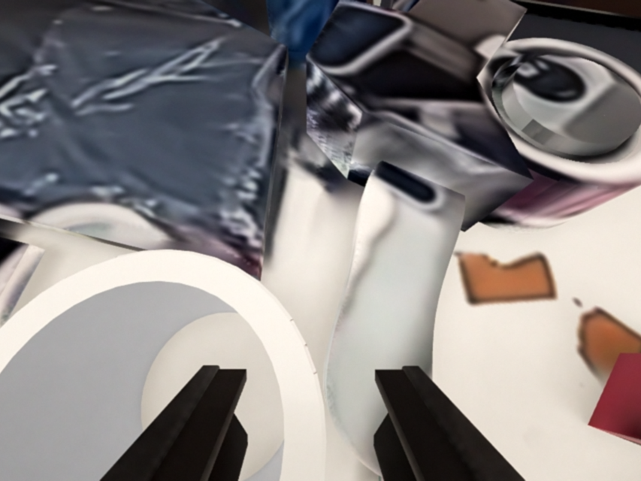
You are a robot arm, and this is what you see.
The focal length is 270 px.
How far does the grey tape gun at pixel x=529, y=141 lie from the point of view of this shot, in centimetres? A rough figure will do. ~13 cm.
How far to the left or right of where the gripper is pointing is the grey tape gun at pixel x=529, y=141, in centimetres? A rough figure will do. Right: 11 cm.
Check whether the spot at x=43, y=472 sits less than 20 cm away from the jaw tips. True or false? True.
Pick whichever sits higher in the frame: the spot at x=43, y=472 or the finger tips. The finger tips.
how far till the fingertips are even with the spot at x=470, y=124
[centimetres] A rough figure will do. ~6 cm.
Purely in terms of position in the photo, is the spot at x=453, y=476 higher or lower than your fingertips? Lower.
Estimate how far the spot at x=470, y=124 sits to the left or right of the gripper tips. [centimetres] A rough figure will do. Right: 7 cm.
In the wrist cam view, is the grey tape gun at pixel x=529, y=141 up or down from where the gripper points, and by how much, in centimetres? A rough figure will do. Up: 9 cm.
